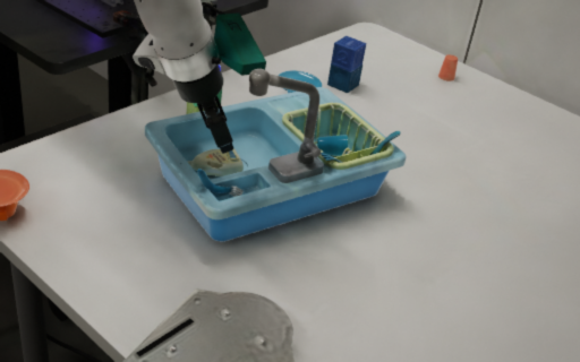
The direct distance between the orange cup at [448, 71] and the dark teal block at [349, 84] works out to 27 centimeters.
The camera depth at the orange cup at [448, 71] is 174 centimeters.
The z-distance from the camera to the grey toy faucet at [284, 173] is 117 centimeters.
The light green dish rack at [350, 161] is at a depth of 123 centimeters.
The grey toy faucet at [284, 173] and the blue block at [349, 49] are 52 centimeters apart.
Relative to the camera, the dark teal block at [349, 84] sits at a depth of 163 centimeters.
From the viewpoint, the blue block at [349, 49] is farther than the spot at pixel [377, 322] by approximately 51 centimeters.
